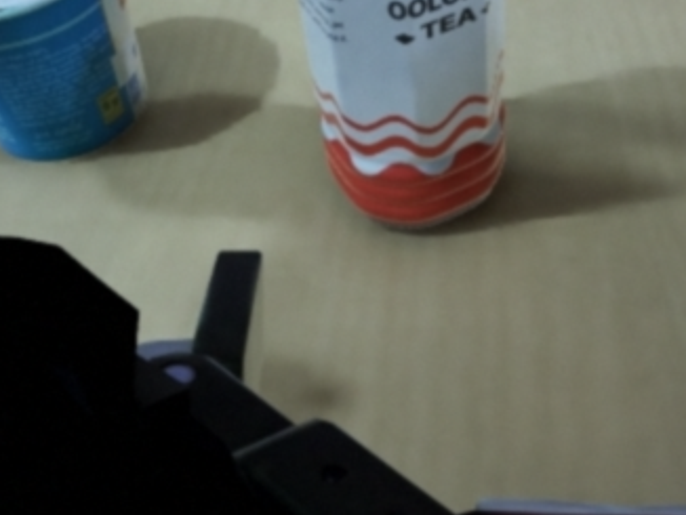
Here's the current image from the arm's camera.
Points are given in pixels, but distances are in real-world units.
The vector from pixel (1,1) to pixel (453,137) has a length of 0.172 m.
Relative to the camera, pixel (83,51) sits at a depth of 0.360 m.
The distance from the camera to pixel (663,158) is 0.357 m.
The segment joining pixel (89,255) and pixel (663,158) has a length of 0.224 m.
Measured from the camera, pixel (453,137) is 0.314 m away.
